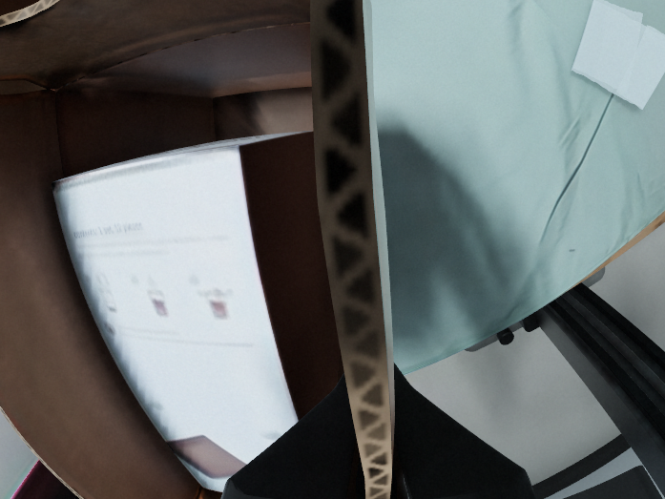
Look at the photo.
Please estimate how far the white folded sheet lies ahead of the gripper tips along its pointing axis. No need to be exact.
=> Roughly 19 centimetres
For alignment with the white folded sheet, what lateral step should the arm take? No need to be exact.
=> 29 centimetres right
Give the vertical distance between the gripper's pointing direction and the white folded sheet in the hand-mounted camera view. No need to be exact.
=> 18 centimetres up
